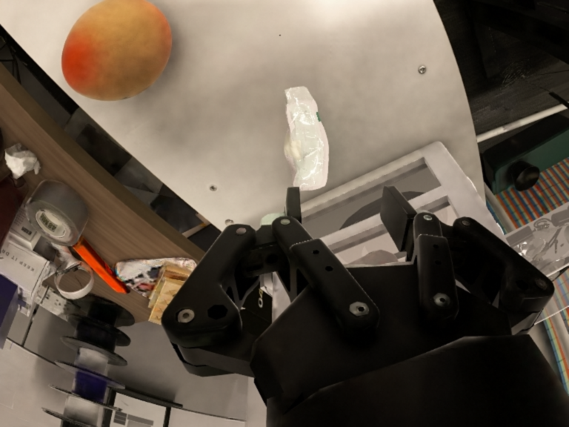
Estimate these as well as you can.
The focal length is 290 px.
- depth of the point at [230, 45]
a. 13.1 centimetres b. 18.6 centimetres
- b
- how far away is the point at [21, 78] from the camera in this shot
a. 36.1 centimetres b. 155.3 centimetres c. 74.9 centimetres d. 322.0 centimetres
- c
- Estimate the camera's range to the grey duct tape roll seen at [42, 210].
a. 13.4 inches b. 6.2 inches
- a
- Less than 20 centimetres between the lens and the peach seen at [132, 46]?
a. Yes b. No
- a
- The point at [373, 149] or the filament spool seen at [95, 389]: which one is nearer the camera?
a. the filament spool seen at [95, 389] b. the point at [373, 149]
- b
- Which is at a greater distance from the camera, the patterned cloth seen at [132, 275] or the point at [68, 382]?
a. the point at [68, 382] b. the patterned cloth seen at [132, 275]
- a
